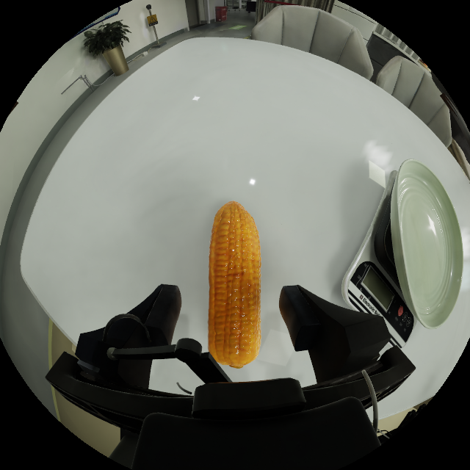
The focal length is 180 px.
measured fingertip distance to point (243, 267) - 2 centimetres
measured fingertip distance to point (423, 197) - 26 centimetres
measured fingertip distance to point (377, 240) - 14 centimetres
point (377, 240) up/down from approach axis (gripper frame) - up by 3 centimetres
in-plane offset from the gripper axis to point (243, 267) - right by 1 centimetre, then up by 2 centimetres
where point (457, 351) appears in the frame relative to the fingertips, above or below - below
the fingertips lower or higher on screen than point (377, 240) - lower
